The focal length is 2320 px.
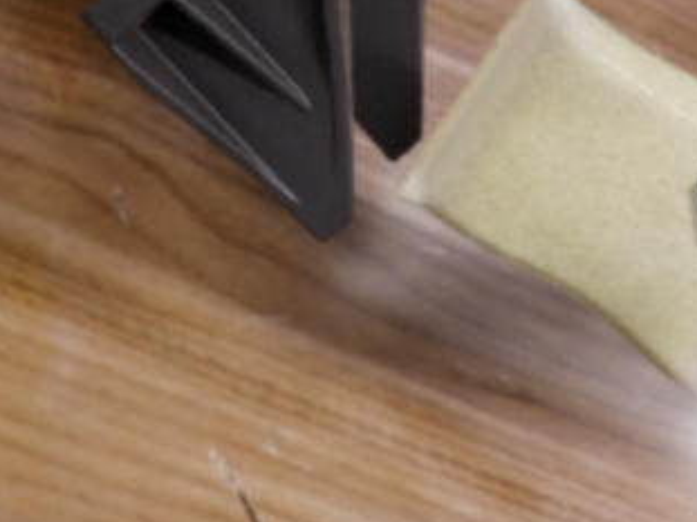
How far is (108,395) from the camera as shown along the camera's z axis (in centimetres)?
77.8

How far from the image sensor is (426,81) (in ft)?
2.609

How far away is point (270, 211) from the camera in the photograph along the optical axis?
31.03 inches

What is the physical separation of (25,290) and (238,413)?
0.082m

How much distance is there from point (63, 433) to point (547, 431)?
0.161 metres

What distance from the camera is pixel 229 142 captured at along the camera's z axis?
0.604 metres

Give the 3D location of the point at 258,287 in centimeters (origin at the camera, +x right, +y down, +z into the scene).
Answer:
(-3.0, 0.9, 78.4)

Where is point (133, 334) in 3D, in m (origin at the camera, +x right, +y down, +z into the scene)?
(-0.072, 0.025, 0.781)

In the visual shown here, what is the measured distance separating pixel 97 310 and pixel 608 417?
175 millimetres

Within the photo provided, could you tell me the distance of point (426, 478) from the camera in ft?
2.536

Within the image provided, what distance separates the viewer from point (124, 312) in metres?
0.783

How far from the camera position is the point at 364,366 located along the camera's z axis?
779mm

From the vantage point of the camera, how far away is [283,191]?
61.0 centimetres
